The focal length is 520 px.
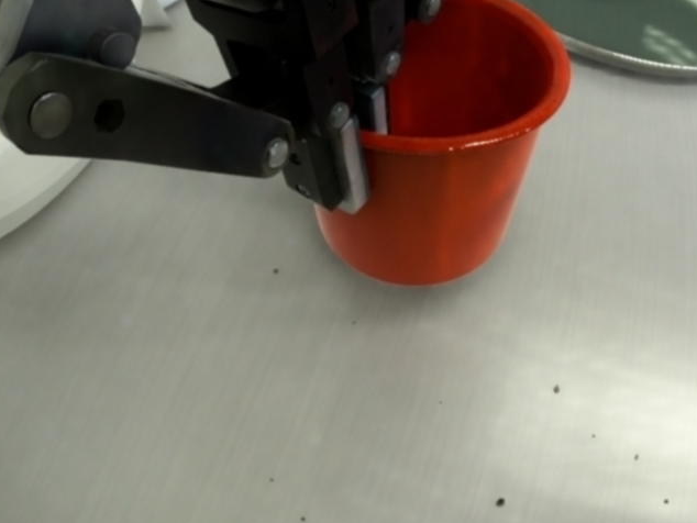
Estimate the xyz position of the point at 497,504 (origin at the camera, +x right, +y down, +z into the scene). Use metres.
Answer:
(0.054, 0.089, 0.169)

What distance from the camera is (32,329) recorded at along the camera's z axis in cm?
23.1

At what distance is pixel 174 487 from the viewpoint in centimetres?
18.6

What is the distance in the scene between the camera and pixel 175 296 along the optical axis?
0.758ft

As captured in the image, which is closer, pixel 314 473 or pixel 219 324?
pixel 314 473

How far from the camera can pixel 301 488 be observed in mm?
182

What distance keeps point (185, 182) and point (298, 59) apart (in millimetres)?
198

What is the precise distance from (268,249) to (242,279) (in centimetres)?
1.9

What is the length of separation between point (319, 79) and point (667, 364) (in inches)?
7.31

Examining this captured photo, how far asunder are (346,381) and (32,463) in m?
0.153

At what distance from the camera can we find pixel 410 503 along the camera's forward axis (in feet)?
0.572

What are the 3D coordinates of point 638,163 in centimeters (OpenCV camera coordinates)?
(15.3, -5.3, 24.1)

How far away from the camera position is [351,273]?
0.227 m

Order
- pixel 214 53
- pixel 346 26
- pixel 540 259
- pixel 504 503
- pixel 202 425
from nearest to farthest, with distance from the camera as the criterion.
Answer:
pixel 346 26 < pixel 504 503 < pixel 202 425 < pixel 540 259 < pixel 214 53

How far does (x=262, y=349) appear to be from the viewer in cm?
21.3

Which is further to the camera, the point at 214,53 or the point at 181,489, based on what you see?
the point at 214,53

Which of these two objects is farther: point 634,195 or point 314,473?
point 634,195

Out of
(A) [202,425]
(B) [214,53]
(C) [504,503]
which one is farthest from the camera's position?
(B) [214,53]

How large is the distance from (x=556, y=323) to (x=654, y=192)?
96 mm

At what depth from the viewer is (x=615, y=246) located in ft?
0.714

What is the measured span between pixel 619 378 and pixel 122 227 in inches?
9.84

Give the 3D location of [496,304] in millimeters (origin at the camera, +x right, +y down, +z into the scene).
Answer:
(62, 18, 211)

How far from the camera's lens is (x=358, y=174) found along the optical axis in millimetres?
130
